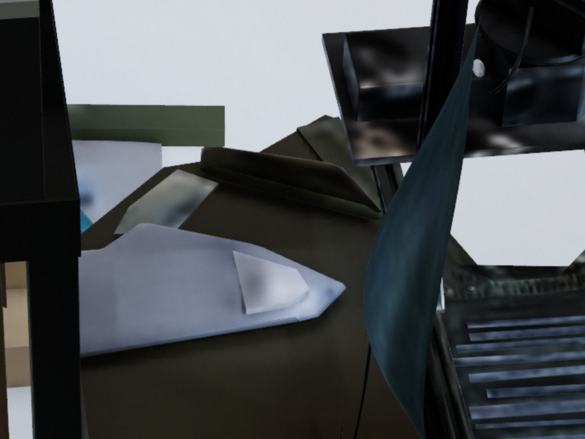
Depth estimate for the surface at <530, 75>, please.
6.6 ft.
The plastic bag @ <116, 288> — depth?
7.4 ft.
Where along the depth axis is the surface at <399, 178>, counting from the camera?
6.6 ft.
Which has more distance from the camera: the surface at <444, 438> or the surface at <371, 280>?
The surface at <444, 438>.
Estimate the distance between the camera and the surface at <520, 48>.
6.5 ft.
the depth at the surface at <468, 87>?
5.2 ft.
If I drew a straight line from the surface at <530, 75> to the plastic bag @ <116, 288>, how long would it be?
1.5 ft.
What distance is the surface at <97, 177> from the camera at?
10.2 ft.
